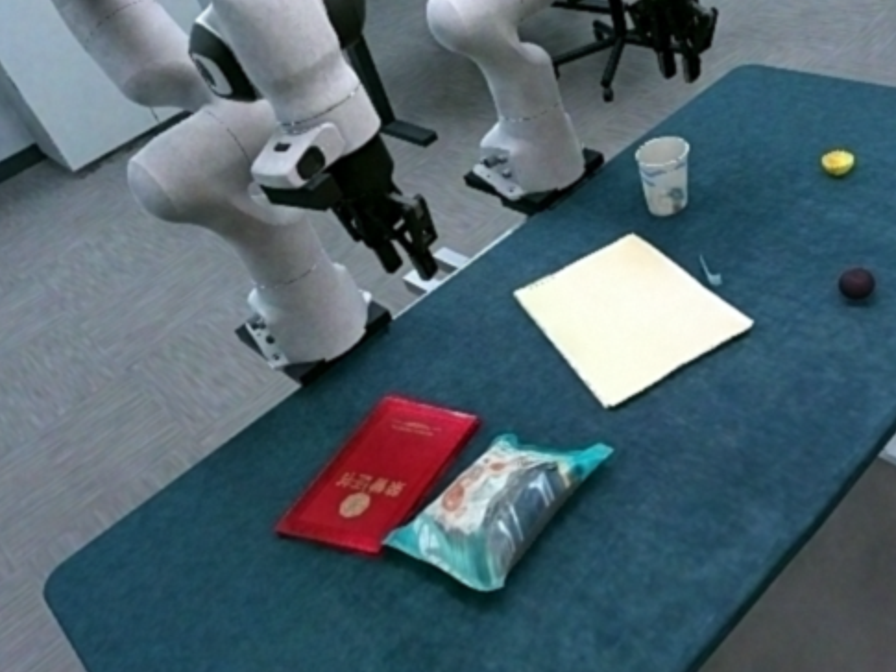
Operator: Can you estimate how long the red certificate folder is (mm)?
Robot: 226 millimetres
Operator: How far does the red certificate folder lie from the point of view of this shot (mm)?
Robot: 1140 millimetres
